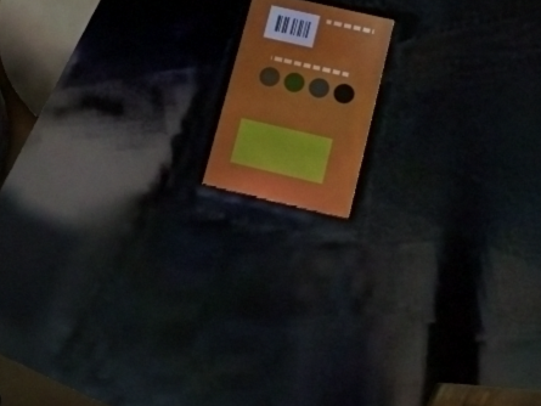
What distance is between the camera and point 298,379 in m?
0.797

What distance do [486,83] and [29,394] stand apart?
711mm

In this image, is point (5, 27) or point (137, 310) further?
point (5, 27)

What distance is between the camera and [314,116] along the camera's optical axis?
0.841 meters

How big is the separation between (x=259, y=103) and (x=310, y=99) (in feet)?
0.151

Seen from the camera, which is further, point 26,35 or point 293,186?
point 26,35

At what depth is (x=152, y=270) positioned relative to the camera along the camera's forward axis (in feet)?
2.703

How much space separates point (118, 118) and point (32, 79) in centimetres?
46.2

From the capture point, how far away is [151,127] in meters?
0.853

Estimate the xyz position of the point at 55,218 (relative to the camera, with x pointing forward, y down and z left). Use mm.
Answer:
(838, 14, 191)

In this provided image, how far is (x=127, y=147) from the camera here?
85.0 cm

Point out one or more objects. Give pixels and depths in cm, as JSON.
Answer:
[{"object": "orange book", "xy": [319, 79], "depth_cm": 84.8}]

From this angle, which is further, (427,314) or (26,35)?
(26,35)

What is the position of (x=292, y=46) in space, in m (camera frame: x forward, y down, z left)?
(0.856, -0.142, -0.020)

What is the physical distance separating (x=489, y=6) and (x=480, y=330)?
29.5 cm

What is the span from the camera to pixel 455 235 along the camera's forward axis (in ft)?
2.684

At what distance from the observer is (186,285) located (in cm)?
82.0

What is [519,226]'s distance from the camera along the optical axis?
0.817 m
